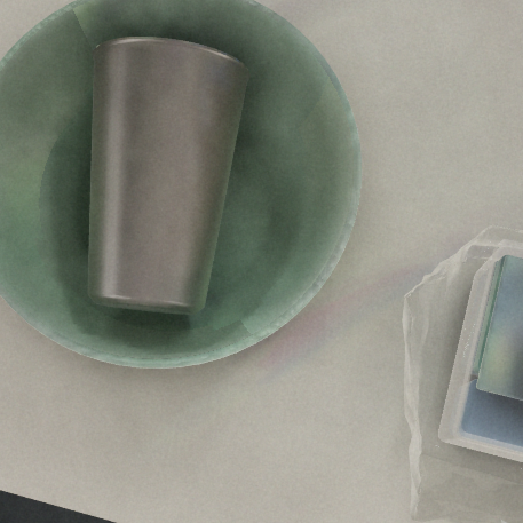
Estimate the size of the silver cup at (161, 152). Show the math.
Physical span ≈ 9.2 cm
Edge pixels: (143, 311), (174, 39)
Span in the image = √((174 - 143)² + (311 - 39)²) = 274 px
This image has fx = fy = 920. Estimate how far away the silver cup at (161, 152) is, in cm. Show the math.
Distance = focal length × physical span / span in the image = 920 × 9.2 / 274 = 30.9 cm
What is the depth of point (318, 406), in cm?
35.9
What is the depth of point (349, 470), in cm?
35.5
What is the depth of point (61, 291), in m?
0.345
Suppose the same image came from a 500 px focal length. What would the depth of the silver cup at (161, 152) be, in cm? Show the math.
Distance = focal length × physical span / span in the image = 500 × 9.2 / 274 = 16.8 cm
